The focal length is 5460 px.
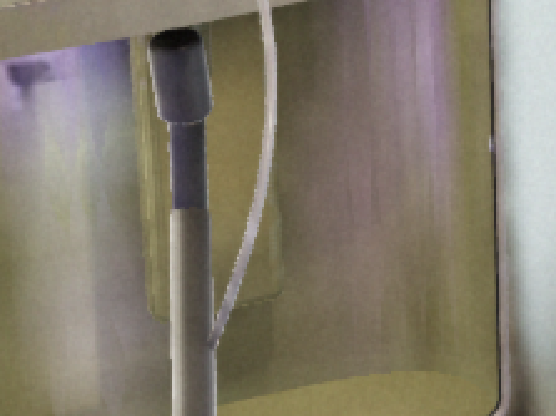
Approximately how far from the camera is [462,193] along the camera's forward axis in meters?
2.74

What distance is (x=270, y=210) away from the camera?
2.71 meters

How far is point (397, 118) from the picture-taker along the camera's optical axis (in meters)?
2.73

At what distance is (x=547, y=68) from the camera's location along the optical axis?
8.795 ft

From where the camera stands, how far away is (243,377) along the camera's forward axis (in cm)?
278.4

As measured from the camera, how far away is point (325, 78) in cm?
271.1

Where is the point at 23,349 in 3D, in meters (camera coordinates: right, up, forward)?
(-0.127, -0.071, 2.731)

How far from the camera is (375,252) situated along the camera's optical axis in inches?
109.00

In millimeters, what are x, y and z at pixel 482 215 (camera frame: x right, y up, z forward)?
(102, -4, 2729)

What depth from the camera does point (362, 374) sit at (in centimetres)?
280.5

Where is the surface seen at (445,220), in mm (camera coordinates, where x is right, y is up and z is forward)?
(84, -6, 2755)

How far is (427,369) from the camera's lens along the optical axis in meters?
2.81
